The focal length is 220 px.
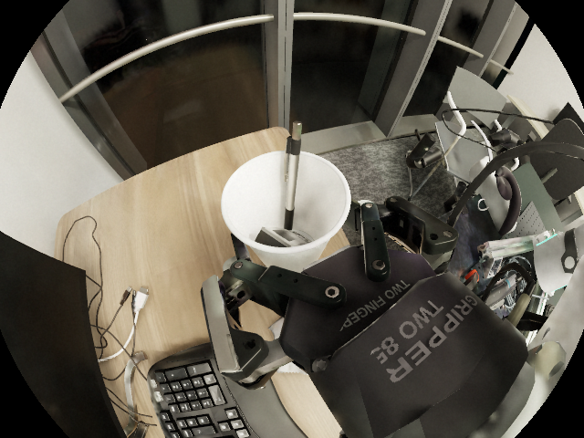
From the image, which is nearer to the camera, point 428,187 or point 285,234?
point 285,234

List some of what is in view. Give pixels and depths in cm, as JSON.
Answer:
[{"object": "silver pen", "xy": [293, 147], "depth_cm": 15.3}, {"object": "black cables", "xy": [122, 299], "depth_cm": 30.4}, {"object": "headset", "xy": [502, 205], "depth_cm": 37.3}]

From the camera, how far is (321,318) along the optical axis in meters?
0.08

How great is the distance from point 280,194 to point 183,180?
1.075ft

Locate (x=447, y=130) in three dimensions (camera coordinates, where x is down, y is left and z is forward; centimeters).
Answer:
(-56.2, -99.3, 104.1)

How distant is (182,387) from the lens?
224mm

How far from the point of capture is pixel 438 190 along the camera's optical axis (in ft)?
4.46

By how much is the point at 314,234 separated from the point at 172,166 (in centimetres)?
40.2

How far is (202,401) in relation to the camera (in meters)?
0.22

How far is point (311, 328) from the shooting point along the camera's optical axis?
0.08 meters

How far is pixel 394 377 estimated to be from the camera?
0.131 ft

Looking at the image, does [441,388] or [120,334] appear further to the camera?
[120,334]

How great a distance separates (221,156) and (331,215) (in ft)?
1.21

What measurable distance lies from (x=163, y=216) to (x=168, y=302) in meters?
0.17

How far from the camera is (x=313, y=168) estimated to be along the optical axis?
17.0cm

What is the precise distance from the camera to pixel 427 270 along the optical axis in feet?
0.29

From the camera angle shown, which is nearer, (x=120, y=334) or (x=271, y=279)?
(x=271, y=279)

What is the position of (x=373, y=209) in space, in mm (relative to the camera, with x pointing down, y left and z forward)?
(-6, -53, 134)
